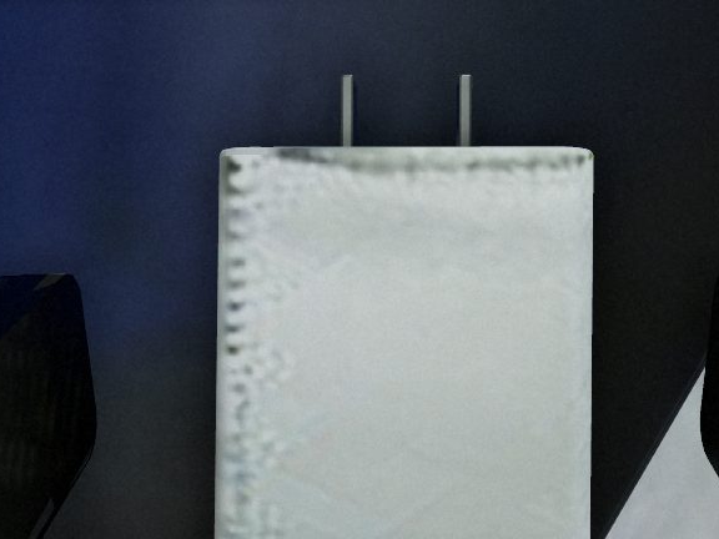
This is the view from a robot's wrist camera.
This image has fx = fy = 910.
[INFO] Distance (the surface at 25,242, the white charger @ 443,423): 6.1 centimeters
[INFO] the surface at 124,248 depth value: 11.6 centimeters
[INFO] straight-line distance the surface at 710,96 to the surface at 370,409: 5.7 centimeters
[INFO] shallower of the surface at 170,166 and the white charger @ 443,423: the white charger @ 443,423
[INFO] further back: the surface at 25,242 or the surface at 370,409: the surface at 25,242
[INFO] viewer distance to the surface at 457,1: 10.8 centimeters
